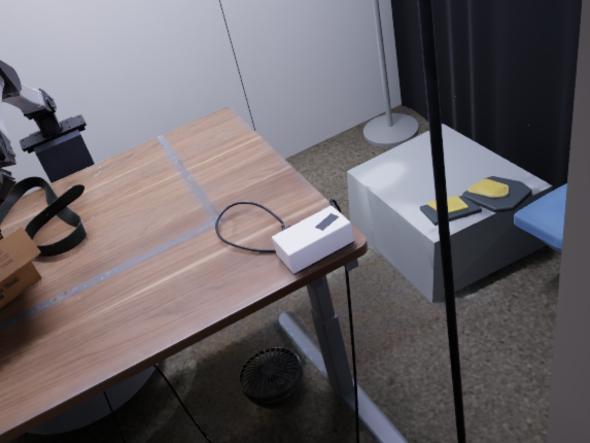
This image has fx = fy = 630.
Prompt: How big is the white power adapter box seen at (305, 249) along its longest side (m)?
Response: 0.15 m

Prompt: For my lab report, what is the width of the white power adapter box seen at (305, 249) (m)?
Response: 0.09 m

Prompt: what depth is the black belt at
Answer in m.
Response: 1.54 m

